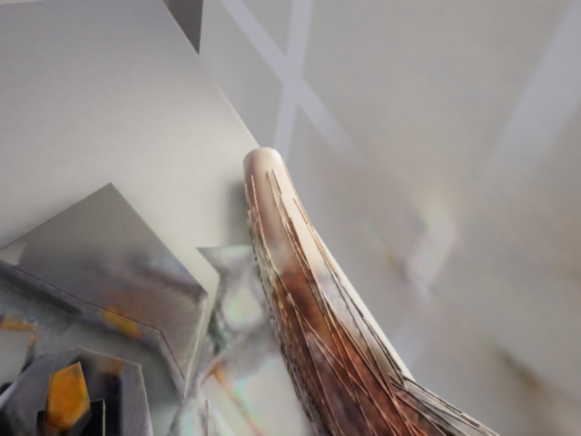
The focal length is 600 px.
From the lens, point [328, 292] is about 33.4 cm away.
The estimated depth of point [378, 403] from the camera is 29.2 cm.
The grey angular block at [96, 249] has a depth from the camera of 35.2 cm.
The camera is separated from point [408, 411] by 29.3 cm.
As far as I can tell, point [302, 402] is 32.0 cm from the camera.
